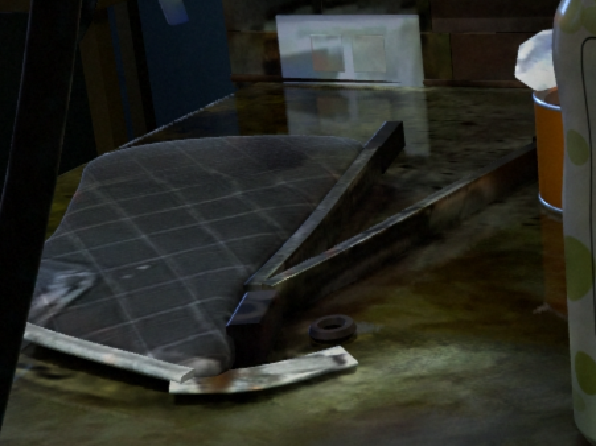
[request] the depth at the spot at pixel column 35, row 445 in m? Reply in plain English.
[reply] The camera is 0.517 m from the spot at pixel column 35, row 445.
[request] What's the camera's distance to the spot at pixel column 226, row 247 in m? Reply in plain English.
[reply] The camera is 0.659 m from the spot at pixel column 226, row 247.
[request] Who's closer to the camera, the spot at pixel column 282, row 79 or the spot at pixel column 373, row 217? Reply in plain English.
[reply] The spot at pixel column 373, row 217, it seems.
